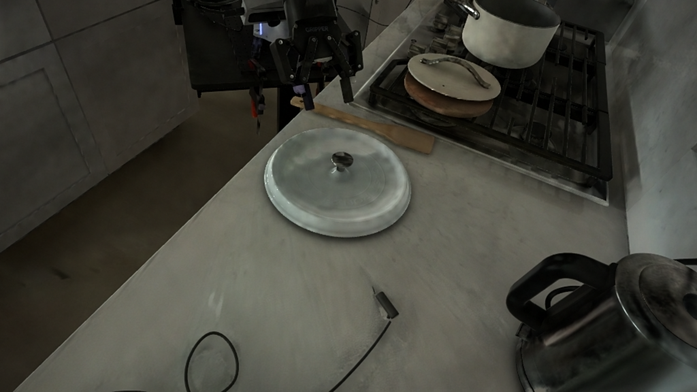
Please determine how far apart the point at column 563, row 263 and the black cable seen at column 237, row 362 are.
About 14 inches
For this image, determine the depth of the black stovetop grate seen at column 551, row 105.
About 33 inches
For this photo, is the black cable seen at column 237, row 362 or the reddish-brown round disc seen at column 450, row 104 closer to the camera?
The black cable
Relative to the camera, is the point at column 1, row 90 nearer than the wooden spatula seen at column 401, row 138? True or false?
False
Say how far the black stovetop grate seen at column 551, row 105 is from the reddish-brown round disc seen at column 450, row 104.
About 10 inches
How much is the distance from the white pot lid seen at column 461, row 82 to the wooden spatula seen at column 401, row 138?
About 7 inches
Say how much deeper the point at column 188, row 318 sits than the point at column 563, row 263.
About 3 inches
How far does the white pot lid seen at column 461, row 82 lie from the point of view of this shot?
About 32 inches
